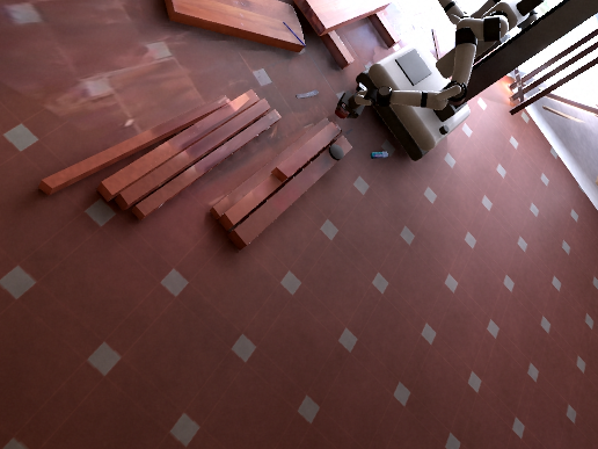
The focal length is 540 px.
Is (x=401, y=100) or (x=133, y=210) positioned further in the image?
(x=401, y=100)

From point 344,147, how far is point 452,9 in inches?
35.52

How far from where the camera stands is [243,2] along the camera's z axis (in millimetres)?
2308

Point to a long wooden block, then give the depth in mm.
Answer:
[140, 167], 1769 mm

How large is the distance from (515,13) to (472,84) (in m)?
0.353

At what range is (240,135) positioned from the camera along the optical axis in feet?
6.737

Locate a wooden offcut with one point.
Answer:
(281, 169)

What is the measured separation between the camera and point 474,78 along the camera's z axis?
7.791 feet

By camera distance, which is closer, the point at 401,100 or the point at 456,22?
the point at 401,100

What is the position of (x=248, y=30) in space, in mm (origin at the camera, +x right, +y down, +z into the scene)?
(-208, -801, 2263)

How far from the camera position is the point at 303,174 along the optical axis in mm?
2139

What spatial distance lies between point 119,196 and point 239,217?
1.318 feet

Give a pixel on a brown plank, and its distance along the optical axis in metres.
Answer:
[267,20], 2.348 metres

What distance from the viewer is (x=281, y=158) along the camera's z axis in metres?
2.140

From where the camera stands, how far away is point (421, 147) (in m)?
2.504

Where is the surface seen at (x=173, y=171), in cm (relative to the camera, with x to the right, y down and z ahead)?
(-41.7, -17.7, 182.7)

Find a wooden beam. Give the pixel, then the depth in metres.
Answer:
[387, 35], 2.842 metres

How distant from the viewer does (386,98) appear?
7.123 ft

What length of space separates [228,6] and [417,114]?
3.094 ft

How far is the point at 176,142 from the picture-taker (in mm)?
1877

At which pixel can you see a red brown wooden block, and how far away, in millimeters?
(205, 143), 1939 millimeters
